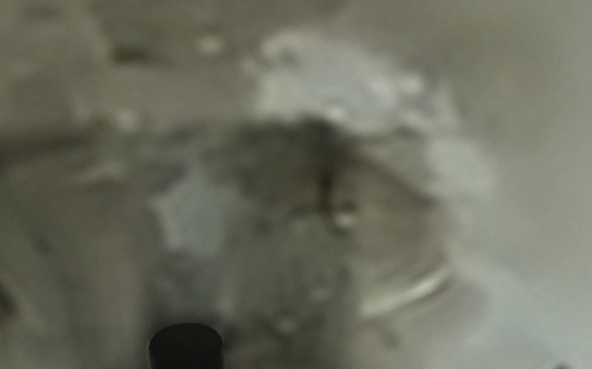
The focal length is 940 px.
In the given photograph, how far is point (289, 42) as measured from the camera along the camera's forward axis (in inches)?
4.12

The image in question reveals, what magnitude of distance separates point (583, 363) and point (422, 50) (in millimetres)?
48

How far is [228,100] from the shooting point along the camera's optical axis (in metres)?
0.106

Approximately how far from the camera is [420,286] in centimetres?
11.8

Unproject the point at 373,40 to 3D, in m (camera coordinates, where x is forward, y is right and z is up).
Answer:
(0.106, 0.009, 0.016)

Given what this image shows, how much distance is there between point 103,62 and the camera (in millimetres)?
103

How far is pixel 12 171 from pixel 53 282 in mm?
15

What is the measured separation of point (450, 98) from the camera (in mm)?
109

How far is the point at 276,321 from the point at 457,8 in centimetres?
4.4

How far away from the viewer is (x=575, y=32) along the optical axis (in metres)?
0.108

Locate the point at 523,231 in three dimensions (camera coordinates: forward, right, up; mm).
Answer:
(117, 28, -6)

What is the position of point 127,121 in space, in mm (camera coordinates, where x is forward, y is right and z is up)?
(106, -19, 7)

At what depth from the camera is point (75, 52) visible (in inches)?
4.03

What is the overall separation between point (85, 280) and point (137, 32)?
1.25 inches

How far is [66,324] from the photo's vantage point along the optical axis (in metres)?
0.115

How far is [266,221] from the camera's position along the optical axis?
11.3 centimetres

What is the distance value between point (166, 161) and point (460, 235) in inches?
1.45
